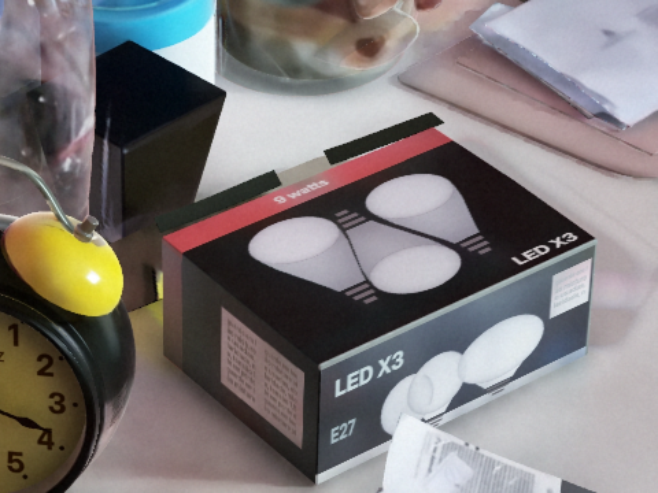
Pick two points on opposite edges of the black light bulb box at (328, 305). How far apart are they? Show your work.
Actual span ≈ 17.1 cm
Edge pixels: (186, 374), (544, 202)
Apparent span = √((544 − 186)² + (374 − 202)²) = 397 px
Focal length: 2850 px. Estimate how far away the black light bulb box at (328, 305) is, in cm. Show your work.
Depth = focal length × actual span ÷ apparent span = 2850 × 17.1 ÷ 397 = 122.8 cm
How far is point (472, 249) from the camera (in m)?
1.204
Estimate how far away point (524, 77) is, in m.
1.429
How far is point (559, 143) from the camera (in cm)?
138.2
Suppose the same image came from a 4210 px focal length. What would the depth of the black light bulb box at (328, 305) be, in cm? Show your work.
Depth = focal length × actual span ÷ apparent span = 4210 × 17.1 ÷ 397 = 181.3 cm
